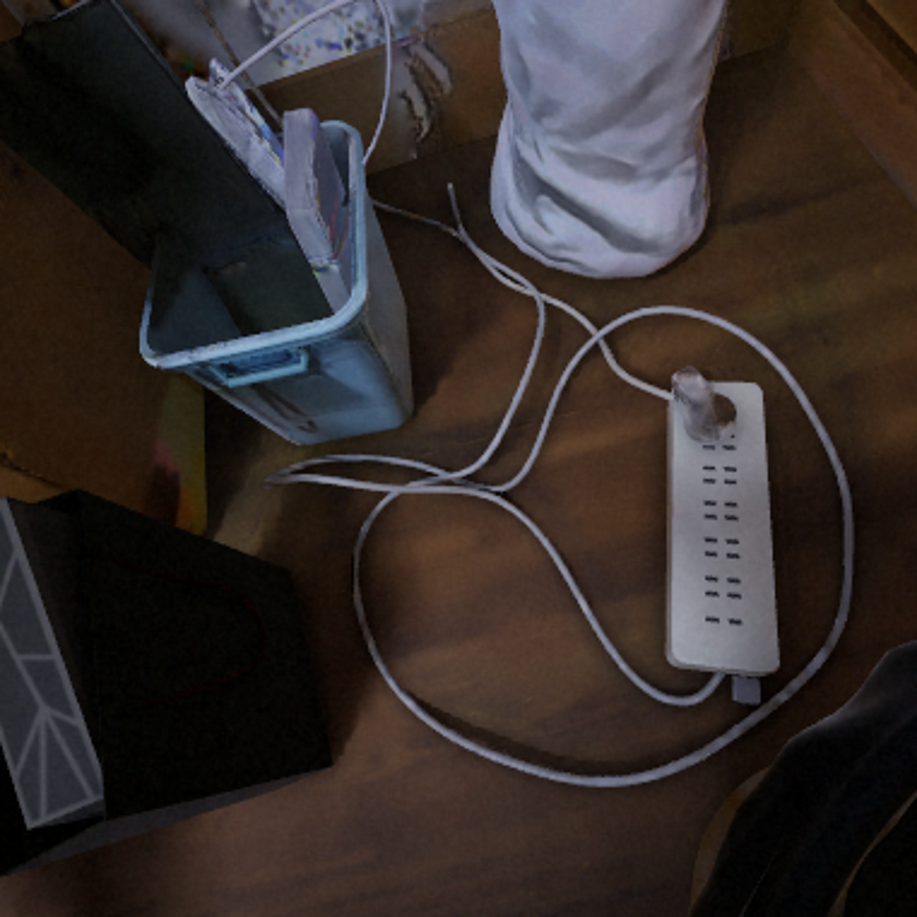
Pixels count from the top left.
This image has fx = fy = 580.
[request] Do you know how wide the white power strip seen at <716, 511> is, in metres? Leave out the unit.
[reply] 0.069
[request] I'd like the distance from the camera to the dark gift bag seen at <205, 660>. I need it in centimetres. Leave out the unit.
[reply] 32.4
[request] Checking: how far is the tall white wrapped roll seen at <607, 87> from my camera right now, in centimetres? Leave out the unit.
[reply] 37.4
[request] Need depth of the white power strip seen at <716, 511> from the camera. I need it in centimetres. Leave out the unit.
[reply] 41.0
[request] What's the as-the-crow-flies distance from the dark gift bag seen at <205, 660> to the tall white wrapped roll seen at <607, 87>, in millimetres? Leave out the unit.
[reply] 425
